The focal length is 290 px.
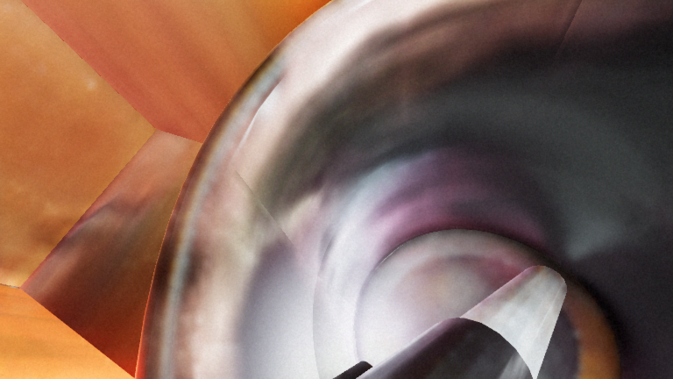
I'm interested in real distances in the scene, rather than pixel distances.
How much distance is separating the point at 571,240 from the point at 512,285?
39mm

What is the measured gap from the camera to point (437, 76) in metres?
0.052

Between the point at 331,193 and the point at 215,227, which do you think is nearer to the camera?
the point at 215,227

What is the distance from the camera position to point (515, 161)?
0.068m

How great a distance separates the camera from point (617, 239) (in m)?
0.066

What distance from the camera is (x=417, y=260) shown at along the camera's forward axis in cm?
9.7

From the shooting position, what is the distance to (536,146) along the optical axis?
0.205ft

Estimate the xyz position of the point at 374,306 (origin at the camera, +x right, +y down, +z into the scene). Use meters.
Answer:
(0.012, 0.037, 0.092)

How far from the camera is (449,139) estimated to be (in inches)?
2.60

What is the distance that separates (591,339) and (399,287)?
51mm

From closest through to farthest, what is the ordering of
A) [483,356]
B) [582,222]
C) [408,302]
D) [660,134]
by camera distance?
[483,356], [660,134], [582,222], [408,302]

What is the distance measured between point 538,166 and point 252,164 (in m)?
0.064

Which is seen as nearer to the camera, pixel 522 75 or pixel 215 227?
pixel 215 227

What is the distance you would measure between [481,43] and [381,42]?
0.017 m

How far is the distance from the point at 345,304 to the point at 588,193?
0.064m

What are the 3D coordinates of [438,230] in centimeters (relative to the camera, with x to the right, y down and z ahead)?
(3.4, 1.4, 9.8)

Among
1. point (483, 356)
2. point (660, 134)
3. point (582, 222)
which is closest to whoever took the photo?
point (483, 356)

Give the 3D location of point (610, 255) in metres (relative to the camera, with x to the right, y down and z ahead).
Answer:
(0.065, 0.016, 0.070)

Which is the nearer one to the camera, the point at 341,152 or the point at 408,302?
the point at 341,152

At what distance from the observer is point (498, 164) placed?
2.77 inches

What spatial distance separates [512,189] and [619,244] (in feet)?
0.080

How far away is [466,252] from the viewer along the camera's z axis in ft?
0.312

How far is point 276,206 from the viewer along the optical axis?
0.138ft
